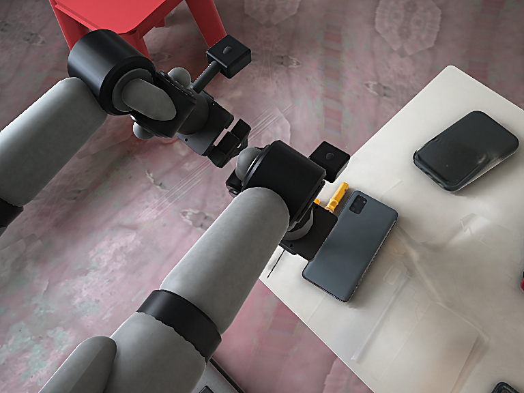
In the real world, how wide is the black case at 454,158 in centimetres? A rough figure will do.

9 centimetres

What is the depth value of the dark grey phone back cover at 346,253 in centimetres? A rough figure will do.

64 centimetres

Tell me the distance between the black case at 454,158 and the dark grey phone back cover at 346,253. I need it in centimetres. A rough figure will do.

23 centimetres

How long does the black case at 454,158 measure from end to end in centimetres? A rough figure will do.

15 centimetres

